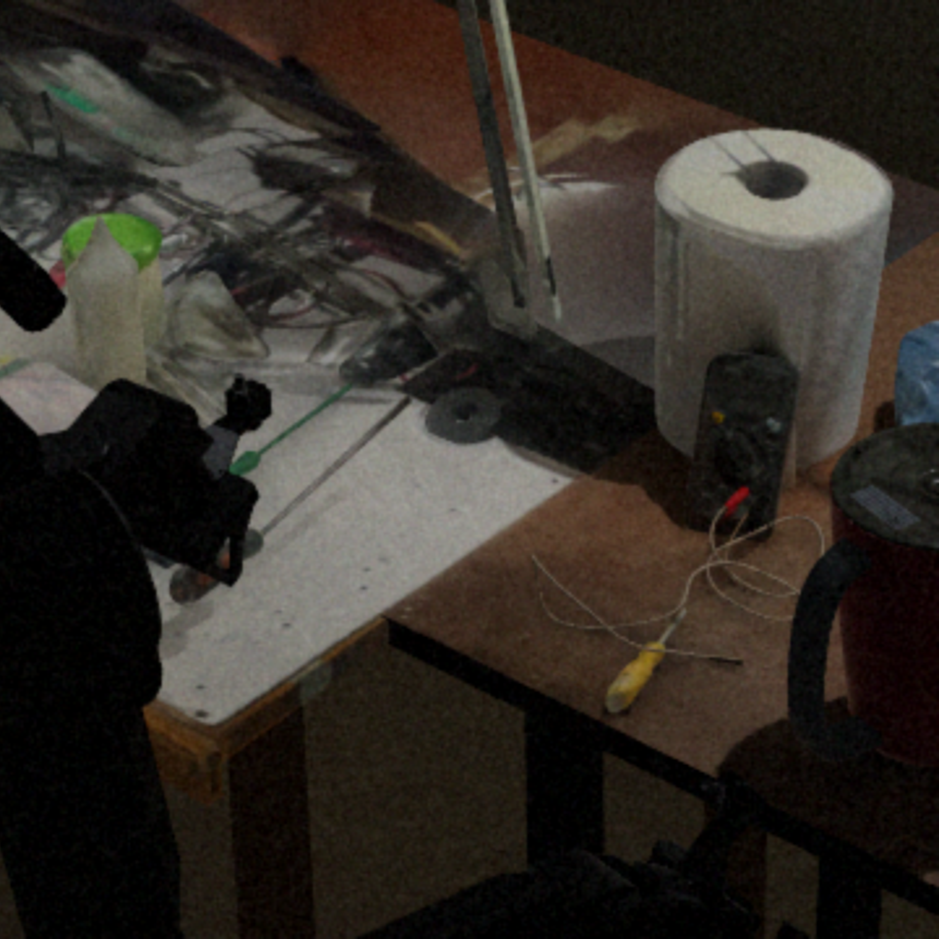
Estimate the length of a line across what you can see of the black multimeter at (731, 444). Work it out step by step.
True size ~ 7.2 cm
Edge pixels: (694, 438), (787, 453)
Size in pixels = sqrt((787 - 694)**2 + (453 - 438)**2) = 94 px
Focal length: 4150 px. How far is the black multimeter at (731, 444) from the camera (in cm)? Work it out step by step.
Depth = focal length * true size / size in pixels = 4150 * 7.2 / 94 = 317.9 cm
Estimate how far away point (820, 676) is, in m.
2.85
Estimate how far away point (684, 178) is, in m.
3.19
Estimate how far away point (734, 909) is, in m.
2.65
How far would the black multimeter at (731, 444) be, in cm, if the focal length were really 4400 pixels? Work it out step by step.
Depth = focal length * true size / size in pixels = 4400 * 7.2 / 94 = 337.0 cm
